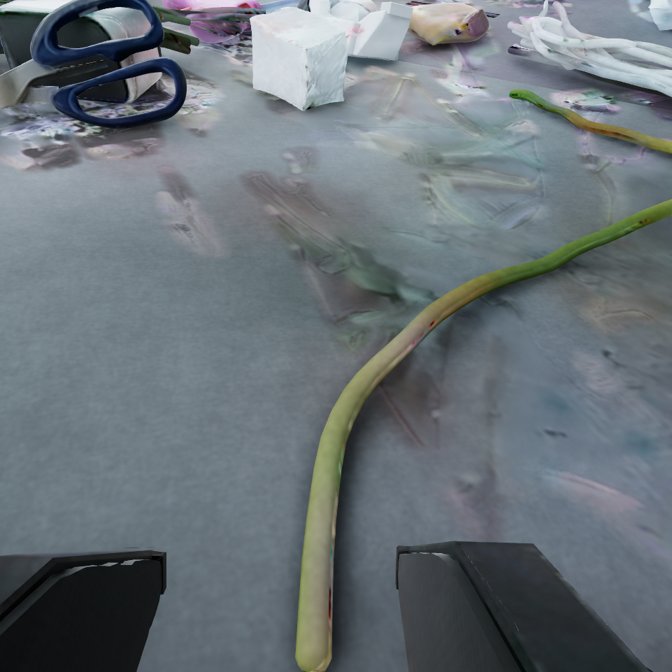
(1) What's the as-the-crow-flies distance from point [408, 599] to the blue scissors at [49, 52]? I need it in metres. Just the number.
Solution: 0.367
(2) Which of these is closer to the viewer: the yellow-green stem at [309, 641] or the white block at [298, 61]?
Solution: yellow-green stem
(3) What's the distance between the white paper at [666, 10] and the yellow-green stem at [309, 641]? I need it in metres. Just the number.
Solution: 0.747
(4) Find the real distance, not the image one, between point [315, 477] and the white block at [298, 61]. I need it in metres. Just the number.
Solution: 0.305
